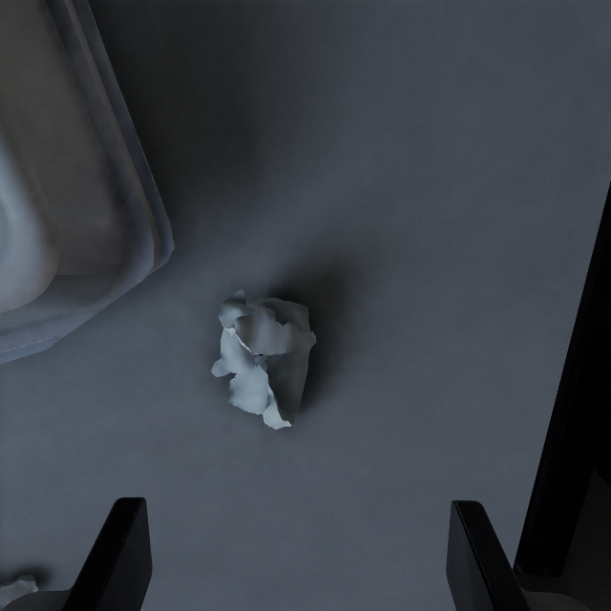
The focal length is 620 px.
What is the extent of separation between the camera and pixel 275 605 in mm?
288

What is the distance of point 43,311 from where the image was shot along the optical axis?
0.190m

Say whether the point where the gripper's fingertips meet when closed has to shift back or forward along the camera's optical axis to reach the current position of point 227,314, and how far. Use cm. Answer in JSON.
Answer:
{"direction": "forward", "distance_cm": 6.3}

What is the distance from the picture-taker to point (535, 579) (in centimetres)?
103.6

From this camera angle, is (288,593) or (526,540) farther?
(526,540)

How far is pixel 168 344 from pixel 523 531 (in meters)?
0.930

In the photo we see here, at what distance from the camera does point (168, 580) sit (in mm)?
283

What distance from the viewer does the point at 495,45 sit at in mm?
221

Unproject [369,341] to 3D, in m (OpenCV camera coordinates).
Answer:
(0.026, 0.015, 0.252)

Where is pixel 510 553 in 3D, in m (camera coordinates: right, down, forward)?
(0.093, 0.113, 0.283)

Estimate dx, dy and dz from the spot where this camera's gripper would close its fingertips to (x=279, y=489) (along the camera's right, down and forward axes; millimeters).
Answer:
(-10, 28, 117)

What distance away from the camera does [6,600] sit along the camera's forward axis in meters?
0.272

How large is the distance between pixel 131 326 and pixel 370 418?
106 millimetres

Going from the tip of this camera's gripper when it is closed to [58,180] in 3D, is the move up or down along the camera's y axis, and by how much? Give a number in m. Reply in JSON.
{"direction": "up", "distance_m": 0.086}

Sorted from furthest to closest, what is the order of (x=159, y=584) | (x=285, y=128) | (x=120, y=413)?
(x=159, y=584) > (x=120, y=413) > (x=285, y=128)

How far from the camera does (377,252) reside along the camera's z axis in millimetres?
242

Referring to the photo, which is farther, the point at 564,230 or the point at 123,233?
the point at 564,230

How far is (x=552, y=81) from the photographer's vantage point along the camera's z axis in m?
0.225

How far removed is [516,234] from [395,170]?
54mm

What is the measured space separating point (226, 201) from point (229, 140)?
2.2cm

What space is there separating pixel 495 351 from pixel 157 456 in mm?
149

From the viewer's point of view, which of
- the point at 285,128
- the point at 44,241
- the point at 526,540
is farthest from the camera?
the point at 526,540

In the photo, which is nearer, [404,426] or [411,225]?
[411,225]

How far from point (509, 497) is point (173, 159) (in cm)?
20.2

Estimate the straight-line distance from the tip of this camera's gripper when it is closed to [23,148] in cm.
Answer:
11.8

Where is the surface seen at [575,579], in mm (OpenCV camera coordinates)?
(450, 458, 1037)

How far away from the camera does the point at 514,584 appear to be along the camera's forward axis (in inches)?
4.53
